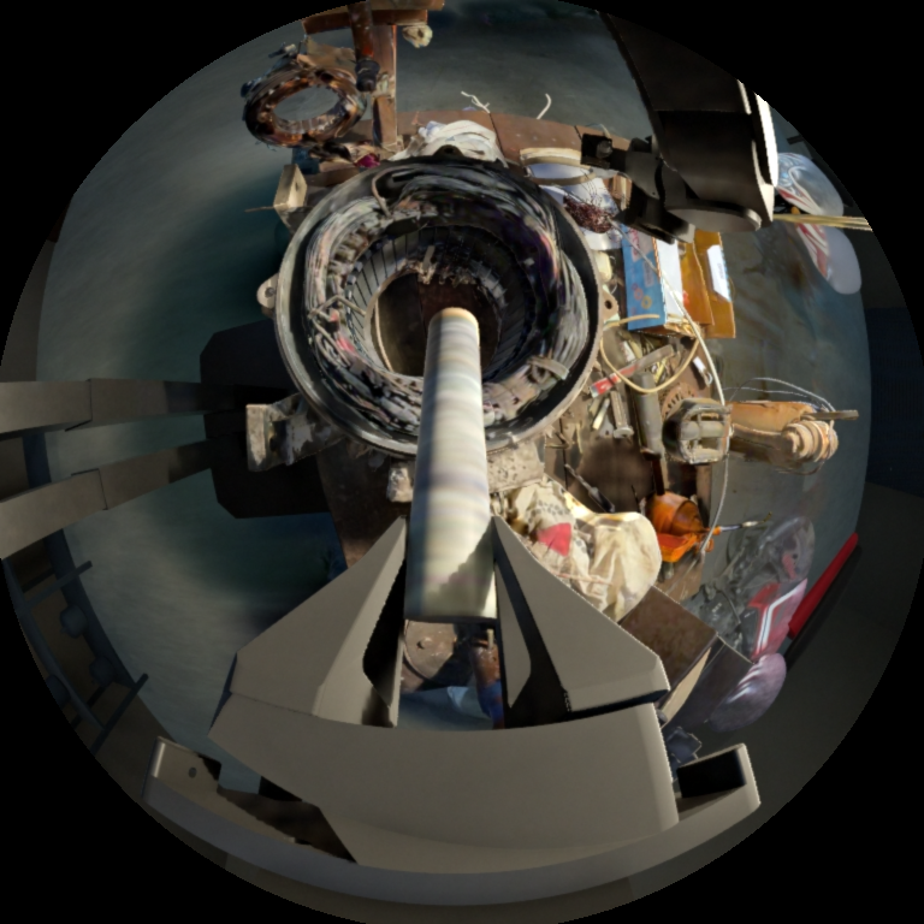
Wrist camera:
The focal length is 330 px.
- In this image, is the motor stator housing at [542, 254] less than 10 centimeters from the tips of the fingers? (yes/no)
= No
